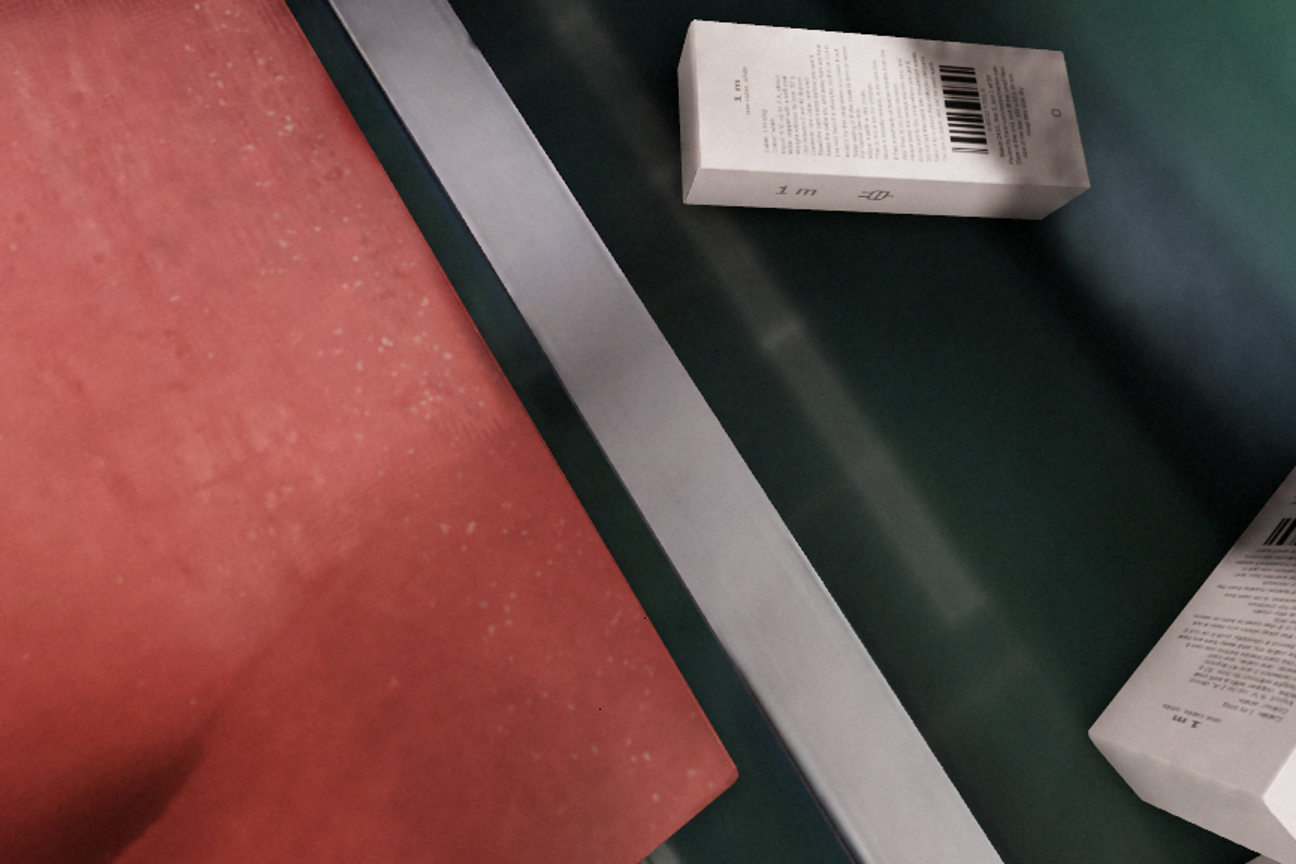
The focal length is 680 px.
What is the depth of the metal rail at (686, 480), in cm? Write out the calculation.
Physical size: about 4.0 cm
Edge pixels: (638, 512), (736, 448)
Apparent size = sqrt((736 - 638)^2 + (512 - 448)^2) = 117 px
Distance from the camera = focal length * physical size / apparent size = 680 * 4.0 / 117 = 23.2 cm
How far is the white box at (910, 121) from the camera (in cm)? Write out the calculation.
Physical size: about 16.0 cm
Edge pixels: (680, 111), (1079, 129)
Apparent size = sqrt((1079 - 680)^2 + (129 - 111)^2) = 399 px
Distance from the camera = focal length * physical size / apparent size = 680 * 16.0 / 399 = 27.3 cm
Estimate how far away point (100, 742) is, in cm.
18.7
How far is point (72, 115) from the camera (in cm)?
23.0
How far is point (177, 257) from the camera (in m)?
0.223
